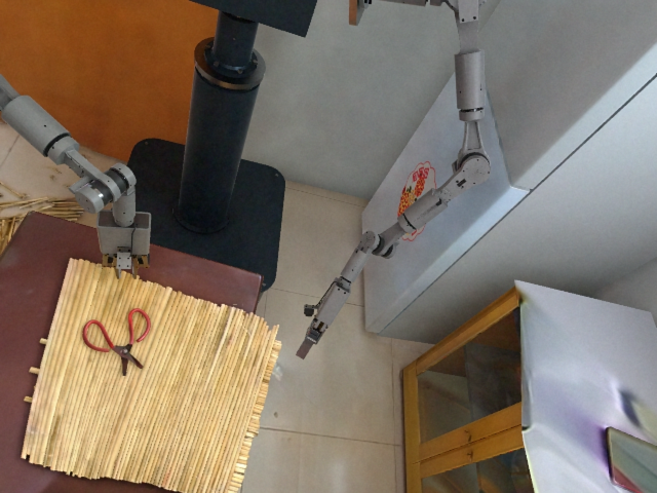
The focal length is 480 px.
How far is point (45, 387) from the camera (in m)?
0.966
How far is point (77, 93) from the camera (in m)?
1.612
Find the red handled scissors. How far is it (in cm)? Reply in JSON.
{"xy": [125, 352], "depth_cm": 104.1}
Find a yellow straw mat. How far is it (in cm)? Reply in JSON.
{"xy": [215, 386], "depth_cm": 107.3}
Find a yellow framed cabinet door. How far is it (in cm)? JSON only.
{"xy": [487, 366], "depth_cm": 125.3}
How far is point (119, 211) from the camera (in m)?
0.883
